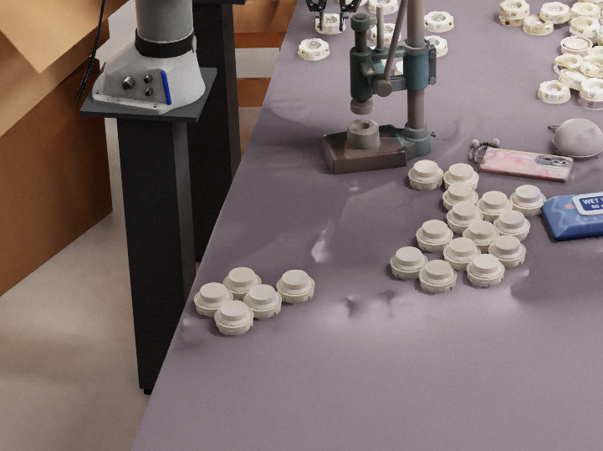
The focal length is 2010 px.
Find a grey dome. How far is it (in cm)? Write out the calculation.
Pixel: (566, 136)
Endpoints: (553, 146), (602, 133)
Span in pixels = √((602 − 553)² + (146 − 133)²) = 51 px
True span ≈ 9.5 cm
Depth = focal length × true span ÷ span in pixels = 2010 × 9.5 ÷ 51 = 374.4 cm
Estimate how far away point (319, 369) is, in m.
3.25
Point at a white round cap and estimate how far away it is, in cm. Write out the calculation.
Pixel: (267, 296)
Endpoints: (253, 286), (273, 315)
Span in pixels = √((273 − 253)² + (315 − 286)²) = 35 px
True span ≈ 6.0 cm
Depth = focal length × true span ÷ span in pixels = 2010 × 6.0 ÷ 35 = 344.6 cm
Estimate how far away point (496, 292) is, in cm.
342.8
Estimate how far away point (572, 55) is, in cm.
411.7
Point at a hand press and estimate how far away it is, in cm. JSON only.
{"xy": [365, 63], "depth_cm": 369.8}
